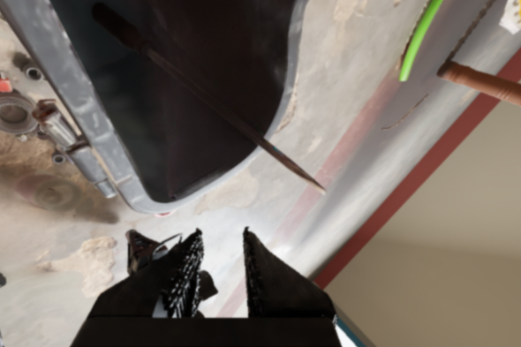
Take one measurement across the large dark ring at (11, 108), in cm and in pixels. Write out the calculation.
Actual size ≈ 5.7 cm
Edges: (11, 92), (11, 134)
Apparent size = 134 - 92 = 42 px
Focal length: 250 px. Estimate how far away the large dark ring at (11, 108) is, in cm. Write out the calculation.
Distance = focal length · actual size / apparent size = 250 · 5.7 / 42 = 33.9 cm
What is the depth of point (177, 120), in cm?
30.8
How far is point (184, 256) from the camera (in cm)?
10.5
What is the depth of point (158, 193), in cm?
23.2
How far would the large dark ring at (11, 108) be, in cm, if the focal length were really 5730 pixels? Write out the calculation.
Distance = focal length · actual size / apparent size = 5730 · 5.7 / 42 = 777.6 cm
